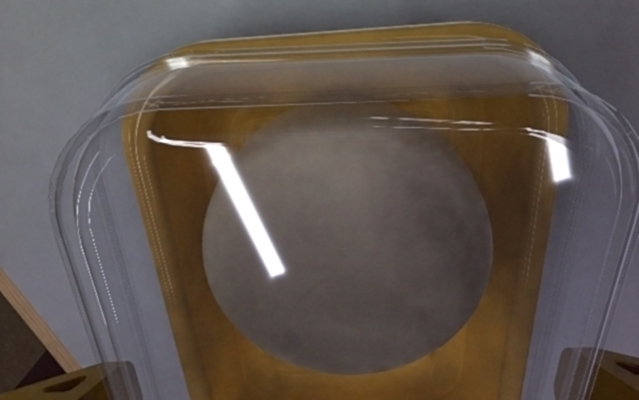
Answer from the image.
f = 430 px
Input: How far away from the viewer does the surface at (347, 26) sit? Use millimeters. Reply in plain English.
Output: From where the picture was taken, the surface at (347, 26) is about 110 mm away.
Input: How far away from the viewer does the surface at (102, 67) sit? Use millimeters. Reply in plain English.
Output: From where the picture was taken, the surface at (102, 67) is about 116 mm away.
Input: How far away from the viewer does the surface at (79, 73) sit? Use millimeters. Reply in plain English.
Output: From where the picture was taken, the surface at (79, 73) is about 117 mm away.
Input: How far away from the viewer does the surface at (295, 2) sit? Use millimeters. Reply in plain English.
Output: From where the picture was taken, the surface at (295, 2) is about 108 mm away.
Input: How far away from the viewer does the surface at (283, 8) sit? Use millimeters. Reply in plain English.
Output: From where the picture was taken, the surface at (283, 8) is about 109 mm away.
Input: How far away from the viewer does the surface at (62, 373) sit? Use millimeters. Reply in plain English.
Output: From where the picture was taken, the surface at (62, 373) is about 336 mm away.
Input: Guess how far the surface at (72, 83) is from the lens. Use millimeters. Reply in plain English.
Output: The range from the camera to the surface at (72, 83) is 118 mm.
